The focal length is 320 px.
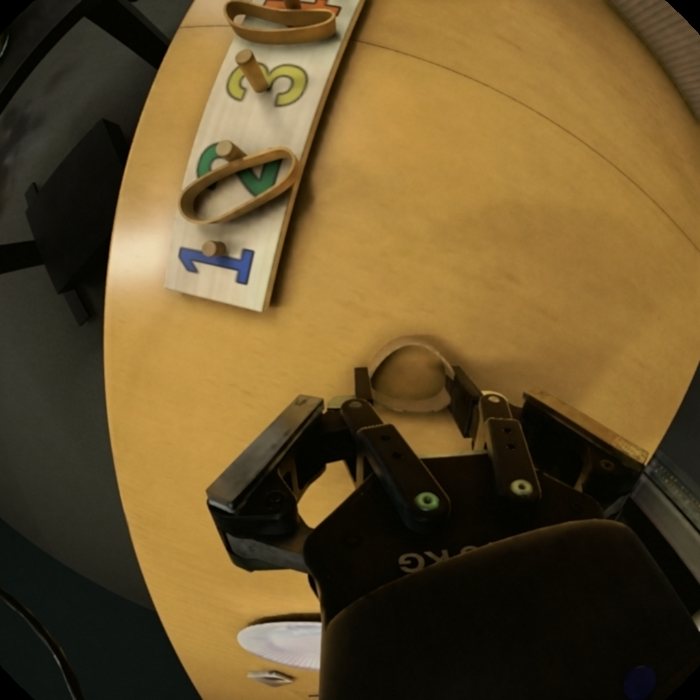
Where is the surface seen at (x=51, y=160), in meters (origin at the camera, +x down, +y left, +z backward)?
(-0.706, 1.114, -0.692)

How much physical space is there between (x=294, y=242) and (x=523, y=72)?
0.160m

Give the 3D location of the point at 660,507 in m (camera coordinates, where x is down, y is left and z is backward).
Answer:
(0.162, -0.319, -0.195)

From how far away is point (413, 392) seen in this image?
0.173 metres

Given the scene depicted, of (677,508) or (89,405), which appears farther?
(89,405)

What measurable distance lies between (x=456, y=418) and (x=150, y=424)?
185 mm

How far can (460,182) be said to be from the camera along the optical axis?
5.39 inches

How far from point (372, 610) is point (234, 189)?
0.150 m

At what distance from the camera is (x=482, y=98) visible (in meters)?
0.120

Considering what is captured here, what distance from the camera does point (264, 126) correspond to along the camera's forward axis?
4.54 inches

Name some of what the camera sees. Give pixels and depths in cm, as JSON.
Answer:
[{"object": "brown ring", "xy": [441, 401], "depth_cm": 16.4}, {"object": "white plate", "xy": [277, 646], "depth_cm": 30.4}, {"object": "small flat square", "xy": [266, 677], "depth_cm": 36.2}]

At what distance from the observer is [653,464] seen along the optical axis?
0.738 feet

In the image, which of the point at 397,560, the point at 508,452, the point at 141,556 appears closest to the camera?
the point at 397,560

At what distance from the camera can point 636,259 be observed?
0.480ft

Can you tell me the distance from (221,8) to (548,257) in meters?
0.232

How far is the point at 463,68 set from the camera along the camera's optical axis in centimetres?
11.5

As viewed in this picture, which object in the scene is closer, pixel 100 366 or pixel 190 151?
pixel 190 151

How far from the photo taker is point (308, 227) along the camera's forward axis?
0.473 feet
